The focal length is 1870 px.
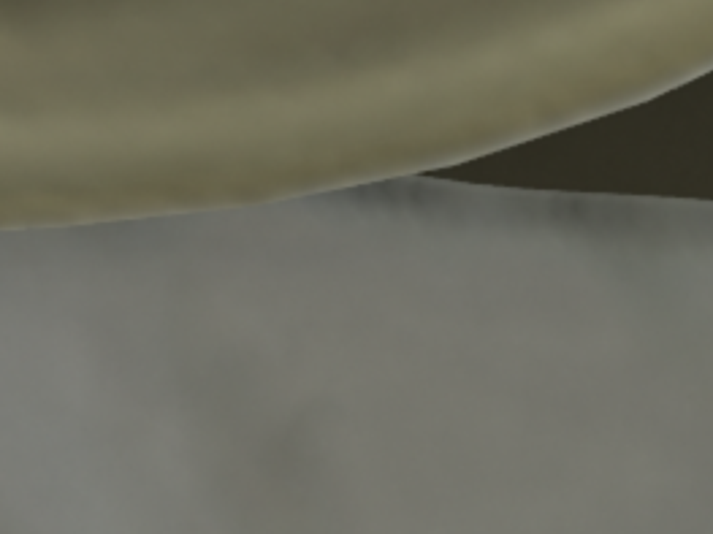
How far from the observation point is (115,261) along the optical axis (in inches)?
4.18

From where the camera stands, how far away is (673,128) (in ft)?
0.47

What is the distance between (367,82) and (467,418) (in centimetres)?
7.6

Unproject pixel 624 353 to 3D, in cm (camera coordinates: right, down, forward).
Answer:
(1.5, 0.5, 10.6)

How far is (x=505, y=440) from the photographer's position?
106mm

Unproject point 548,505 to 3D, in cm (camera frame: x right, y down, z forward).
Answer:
(1.1, 1.3, 10.5)

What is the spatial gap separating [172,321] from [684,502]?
3.0 centimetres

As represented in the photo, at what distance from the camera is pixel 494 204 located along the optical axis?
4.33 inches

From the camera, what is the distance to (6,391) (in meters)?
0.10

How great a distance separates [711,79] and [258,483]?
0.184ft

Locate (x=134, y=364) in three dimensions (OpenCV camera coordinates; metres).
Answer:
(-0.013, 0.006, 0.105)

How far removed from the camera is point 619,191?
141 millimetres

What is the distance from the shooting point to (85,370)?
105mm

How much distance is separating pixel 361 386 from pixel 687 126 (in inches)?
1.84

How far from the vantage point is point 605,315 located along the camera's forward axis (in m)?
0.11

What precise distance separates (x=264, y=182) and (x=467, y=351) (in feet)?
0.25

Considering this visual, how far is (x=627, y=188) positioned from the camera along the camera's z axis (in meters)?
0.14
